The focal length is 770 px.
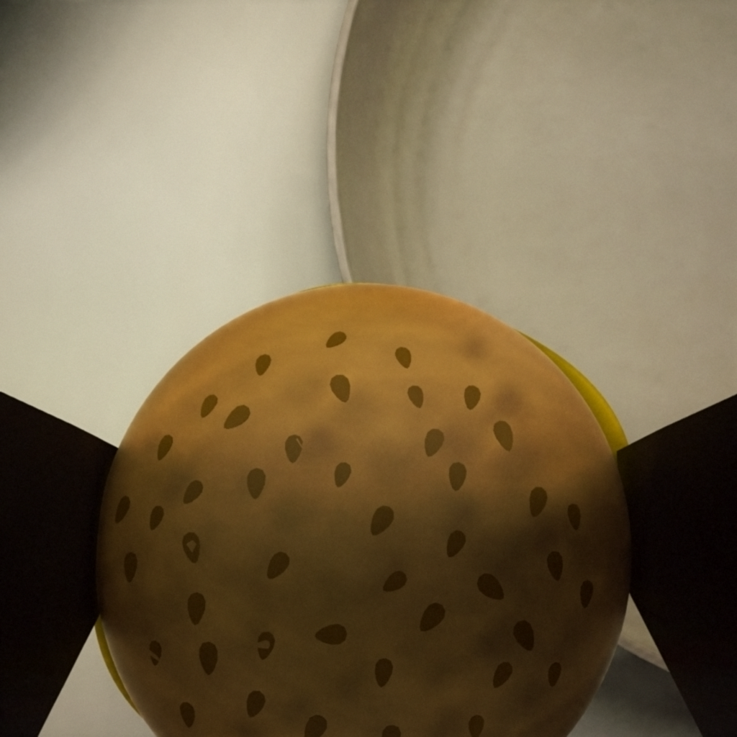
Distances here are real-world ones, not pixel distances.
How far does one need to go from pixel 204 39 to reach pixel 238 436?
0.164 m

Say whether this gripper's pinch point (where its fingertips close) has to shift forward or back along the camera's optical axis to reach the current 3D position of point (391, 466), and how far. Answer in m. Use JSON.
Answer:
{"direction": "back", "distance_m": 0.025}

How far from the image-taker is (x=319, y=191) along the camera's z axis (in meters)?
0.208

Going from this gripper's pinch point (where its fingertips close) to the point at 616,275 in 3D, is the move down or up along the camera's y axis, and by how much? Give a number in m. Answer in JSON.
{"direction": "up", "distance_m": 0.040}

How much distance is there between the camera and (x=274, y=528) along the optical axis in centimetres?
8.0

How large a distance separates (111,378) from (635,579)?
152mm

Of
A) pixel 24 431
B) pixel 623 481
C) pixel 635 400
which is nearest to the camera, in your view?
pixel 24 431

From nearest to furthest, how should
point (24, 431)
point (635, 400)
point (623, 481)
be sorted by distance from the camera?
point (24, 431) → point (623, 481) → point (635, 400)

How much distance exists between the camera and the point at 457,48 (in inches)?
8.06

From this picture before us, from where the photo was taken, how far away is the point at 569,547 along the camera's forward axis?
83 mm

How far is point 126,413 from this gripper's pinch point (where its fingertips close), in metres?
0.117

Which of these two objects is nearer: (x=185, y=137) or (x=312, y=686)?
(x=312, y=686)

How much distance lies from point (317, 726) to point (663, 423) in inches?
5.80

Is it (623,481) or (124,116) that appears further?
(124,116)

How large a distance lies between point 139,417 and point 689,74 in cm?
18.0

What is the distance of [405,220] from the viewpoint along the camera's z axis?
19.8 centimetres

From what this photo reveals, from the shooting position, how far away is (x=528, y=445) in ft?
0.275

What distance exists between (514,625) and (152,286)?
6.07 inches

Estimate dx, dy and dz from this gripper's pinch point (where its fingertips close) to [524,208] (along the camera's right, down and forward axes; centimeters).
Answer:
(4.2, -5.8, 9.7)

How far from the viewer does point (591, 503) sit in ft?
0.280

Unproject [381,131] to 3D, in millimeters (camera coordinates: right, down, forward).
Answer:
(3, -60, 193)

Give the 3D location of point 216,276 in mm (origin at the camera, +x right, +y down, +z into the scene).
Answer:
(-41, -25, 207)

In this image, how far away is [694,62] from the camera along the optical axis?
0.671 ft

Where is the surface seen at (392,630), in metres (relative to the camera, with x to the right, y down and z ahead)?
(0.002, 0.027, 0.078)

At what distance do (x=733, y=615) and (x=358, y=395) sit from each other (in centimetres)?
4.2

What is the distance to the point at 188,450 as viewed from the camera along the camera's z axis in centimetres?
8.4
